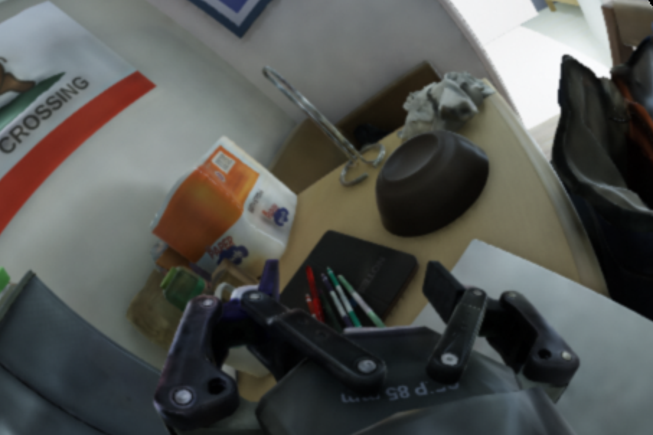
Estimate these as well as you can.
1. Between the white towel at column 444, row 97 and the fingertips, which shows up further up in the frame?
the white towel at column 444, row 97
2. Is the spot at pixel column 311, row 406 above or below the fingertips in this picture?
below
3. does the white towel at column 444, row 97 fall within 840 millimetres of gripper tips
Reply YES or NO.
YES
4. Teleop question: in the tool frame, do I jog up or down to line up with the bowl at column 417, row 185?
up
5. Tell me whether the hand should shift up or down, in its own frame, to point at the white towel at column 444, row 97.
up
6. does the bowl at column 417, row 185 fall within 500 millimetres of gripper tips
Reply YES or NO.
YES
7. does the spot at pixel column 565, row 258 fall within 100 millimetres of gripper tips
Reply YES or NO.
NO
